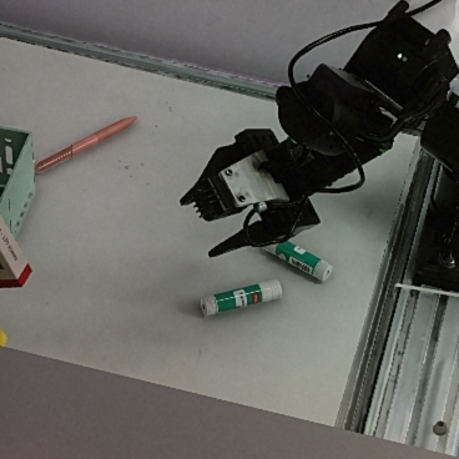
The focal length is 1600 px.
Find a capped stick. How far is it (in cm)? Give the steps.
Position in the image: (216, 299)
Opposite edges: (202, 307), (263, 292)
Size in pixels = √((263 − 202)² + (307 − 292)²) = 63 px
True size ≈ 6.4 cm
Distance from the camera = focal length × true size ÷ size in pixels = 1600 × 6.4 ÷ 63 = 162.5 cm
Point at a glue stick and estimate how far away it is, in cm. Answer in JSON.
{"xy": [322, 272], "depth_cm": 164.7}
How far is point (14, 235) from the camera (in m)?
1.636
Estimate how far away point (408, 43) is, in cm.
142.2
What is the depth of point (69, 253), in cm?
164.5
